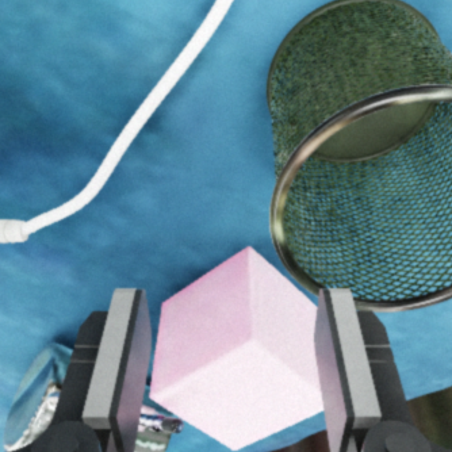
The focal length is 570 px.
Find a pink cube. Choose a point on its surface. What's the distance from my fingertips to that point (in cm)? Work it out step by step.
Where the fingertips would meet: pixel (232, 327), depth: about 13.9 cm
Pink cube: pixel (249, 339), depth: about 26.6 cm
Forward = object depth - fingertip depth = 26.6 - 13.9 = 12.7 cm
Right of the fingertips: about 0.7 cm
Down from the fingertips: about 2.4 cm
Straight-line distance = sqrt(forward^2 + right^2 + down^2) = sqrt(12.7^2 + 0.7^2 + 2.4^2) = 12.9 cm
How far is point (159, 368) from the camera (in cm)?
30.3
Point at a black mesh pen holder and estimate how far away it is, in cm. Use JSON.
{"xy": [370, 106], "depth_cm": 15.5}
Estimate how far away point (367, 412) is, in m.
0.11
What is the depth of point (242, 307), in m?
0.28
